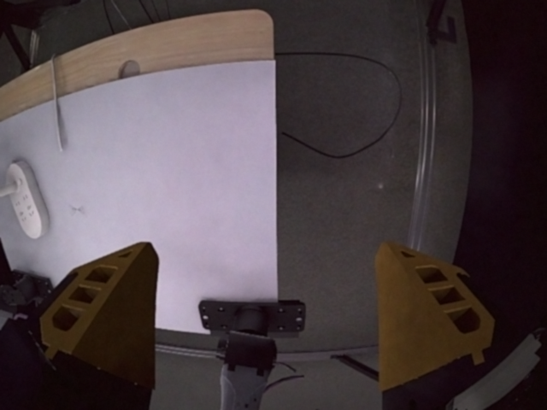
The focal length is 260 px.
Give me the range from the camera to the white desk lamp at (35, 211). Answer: about 38.1 centimeters
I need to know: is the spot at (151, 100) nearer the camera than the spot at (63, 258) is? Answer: yes
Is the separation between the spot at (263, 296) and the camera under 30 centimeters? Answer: no
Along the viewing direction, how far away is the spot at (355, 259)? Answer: about 113.7 centimeters
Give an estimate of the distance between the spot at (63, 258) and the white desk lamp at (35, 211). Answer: about 12.7 centimeters
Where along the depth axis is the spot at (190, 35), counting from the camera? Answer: about 33.9 centimeters
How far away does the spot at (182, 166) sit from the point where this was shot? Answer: about 38.4 centimeters
